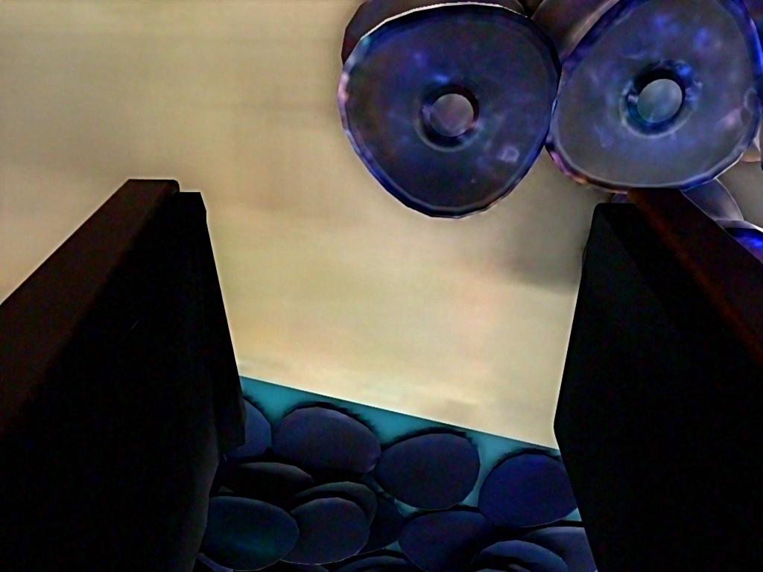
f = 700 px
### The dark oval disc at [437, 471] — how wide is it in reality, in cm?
2.0cm

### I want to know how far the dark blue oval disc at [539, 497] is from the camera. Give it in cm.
13.4cm

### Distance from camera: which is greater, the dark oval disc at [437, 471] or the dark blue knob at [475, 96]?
the dark oval disc

